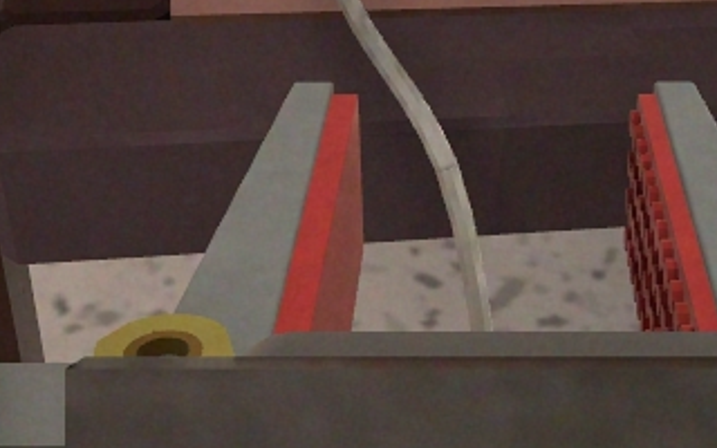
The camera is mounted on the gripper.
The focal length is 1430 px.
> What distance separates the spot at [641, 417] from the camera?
4.1 centimetres.
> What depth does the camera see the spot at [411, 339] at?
5.7 centimetres.
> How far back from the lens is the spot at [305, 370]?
4.2 centimetres.
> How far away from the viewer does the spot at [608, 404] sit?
4.1 centimetres.
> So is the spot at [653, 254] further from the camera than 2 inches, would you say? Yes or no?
Yes.
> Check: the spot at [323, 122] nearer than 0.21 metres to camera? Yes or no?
Yes.
